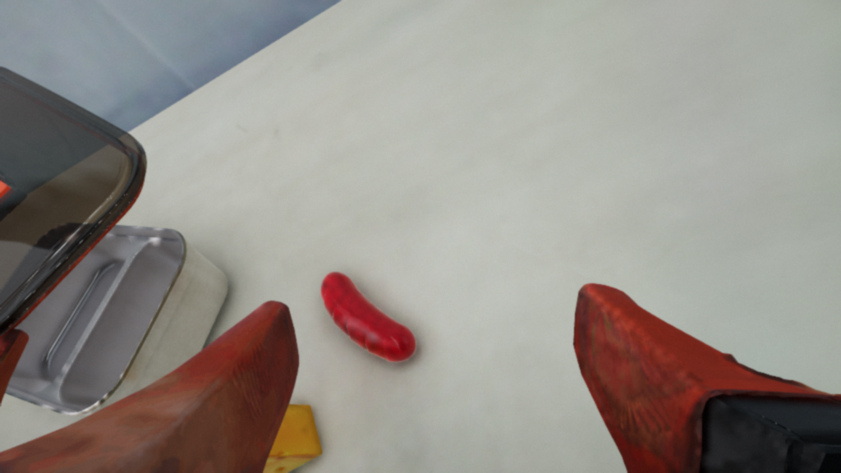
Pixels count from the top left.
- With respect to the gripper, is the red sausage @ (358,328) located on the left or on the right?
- Left.
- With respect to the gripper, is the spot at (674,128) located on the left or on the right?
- Right.
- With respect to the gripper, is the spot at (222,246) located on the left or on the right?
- Left.
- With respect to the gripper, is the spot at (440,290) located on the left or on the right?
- Right.
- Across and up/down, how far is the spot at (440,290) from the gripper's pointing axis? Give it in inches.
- Right: 0.5 in and down: 3.8 in.
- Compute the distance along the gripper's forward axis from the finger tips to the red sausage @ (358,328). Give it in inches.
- Around 5.7 in.
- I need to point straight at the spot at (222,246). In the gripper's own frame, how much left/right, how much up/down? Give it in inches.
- Left: 7.6 in and down: 4.4 in.
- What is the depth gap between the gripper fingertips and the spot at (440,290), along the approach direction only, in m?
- Around 0.175 m.
